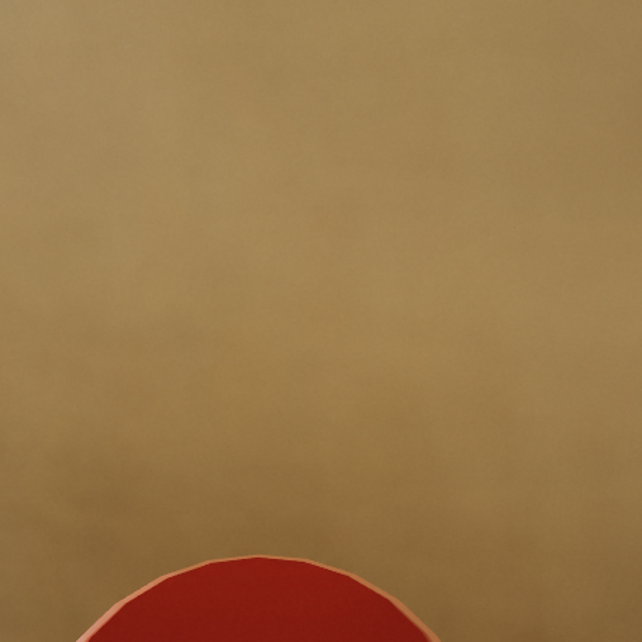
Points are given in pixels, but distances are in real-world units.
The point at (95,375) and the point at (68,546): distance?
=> 6.0 cm
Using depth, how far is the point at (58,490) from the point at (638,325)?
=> 13.7 cm
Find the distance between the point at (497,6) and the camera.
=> 12.9 cm
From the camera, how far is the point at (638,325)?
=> 15.3 cm
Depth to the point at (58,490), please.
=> 22.1 cm
